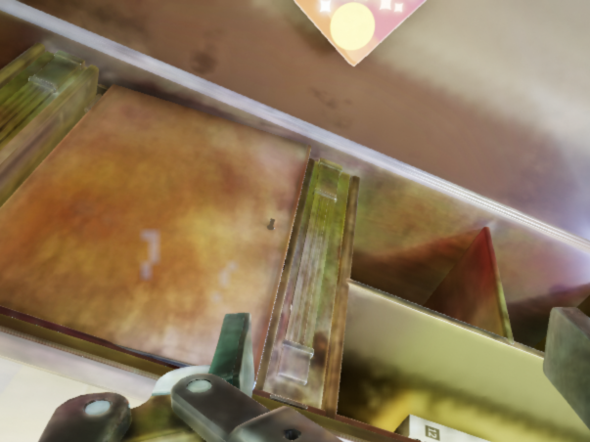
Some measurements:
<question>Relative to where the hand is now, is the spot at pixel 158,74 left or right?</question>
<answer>Left</answer>
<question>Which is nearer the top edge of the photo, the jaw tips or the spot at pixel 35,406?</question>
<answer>The jaw tips</answer>
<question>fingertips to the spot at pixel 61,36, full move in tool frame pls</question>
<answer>Left: 190 millimetres, then up: 98 millimetres, then forward: 276 millimetres</answer>
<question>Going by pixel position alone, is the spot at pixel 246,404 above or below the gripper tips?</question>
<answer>Below</answer>
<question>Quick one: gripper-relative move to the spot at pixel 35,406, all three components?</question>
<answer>Left: 146 millimetres, then down: 67 millimetres, then forward: 65 millimetres</answer>
